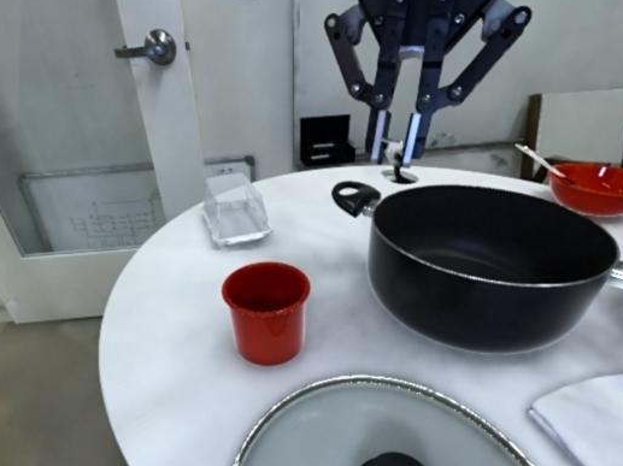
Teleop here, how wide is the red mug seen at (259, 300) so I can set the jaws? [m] 0.08 meters
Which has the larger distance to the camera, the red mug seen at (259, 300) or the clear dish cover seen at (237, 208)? the clear dish cover
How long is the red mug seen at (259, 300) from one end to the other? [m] 0.11 meters
